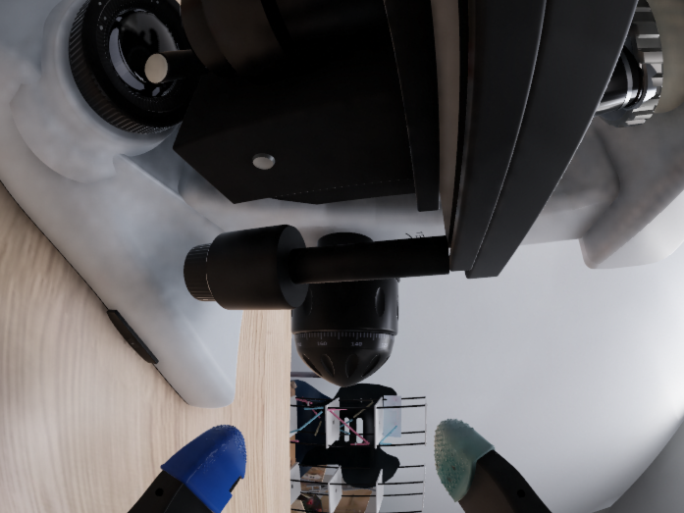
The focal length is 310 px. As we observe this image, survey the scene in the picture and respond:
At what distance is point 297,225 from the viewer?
5.70 inches

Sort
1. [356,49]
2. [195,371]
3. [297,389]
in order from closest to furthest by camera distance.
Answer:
[356,49] < [195,371] < [297,389]

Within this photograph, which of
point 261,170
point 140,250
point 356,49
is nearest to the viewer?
point 356,49

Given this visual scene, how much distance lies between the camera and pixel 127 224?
4.47 inches

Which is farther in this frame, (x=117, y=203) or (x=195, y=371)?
(x=195, y=371)

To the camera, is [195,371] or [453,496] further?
[195,371]

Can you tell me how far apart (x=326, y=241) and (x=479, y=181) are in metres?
0.116

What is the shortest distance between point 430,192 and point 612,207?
10.0 centimetres

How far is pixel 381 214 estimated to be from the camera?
139mm

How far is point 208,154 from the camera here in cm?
8.8

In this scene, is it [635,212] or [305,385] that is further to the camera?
[305,385]

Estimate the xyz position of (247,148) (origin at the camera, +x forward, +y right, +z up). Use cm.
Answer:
(8.7, -2.8, 3.2)

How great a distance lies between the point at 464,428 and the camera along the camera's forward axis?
3.37 inches

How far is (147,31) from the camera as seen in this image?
75mm

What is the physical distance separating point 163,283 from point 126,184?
0.056m

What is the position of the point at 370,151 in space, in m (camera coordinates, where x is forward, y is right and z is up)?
(0.089, 0.008, 0.031)

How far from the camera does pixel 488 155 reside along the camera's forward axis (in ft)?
0.114

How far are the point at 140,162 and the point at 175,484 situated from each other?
0.112m

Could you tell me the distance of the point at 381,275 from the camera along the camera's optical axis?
0.082 metres

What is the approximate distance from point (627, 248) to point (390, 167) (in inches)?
5.31

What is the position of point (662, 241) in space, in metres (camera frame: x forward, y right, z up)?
(0.103, 0.169, 0.008)

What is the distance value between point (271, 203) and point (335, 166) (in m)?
0.046

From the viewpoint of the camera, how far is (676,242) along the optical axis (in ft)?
0.337
